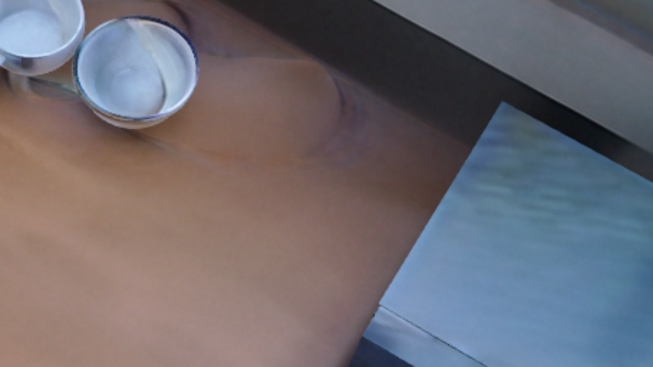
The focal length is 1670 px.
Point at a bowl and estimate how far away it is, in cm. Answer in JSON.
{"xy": [145, 83], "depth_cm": 165.0}
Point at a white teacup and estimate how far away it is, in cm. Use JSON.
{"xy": [39, 13], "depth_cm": 169.4}
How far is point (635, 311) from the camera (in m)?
1.349
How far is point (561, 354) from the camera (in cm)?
132.2
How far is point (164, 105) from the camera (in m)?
1.627
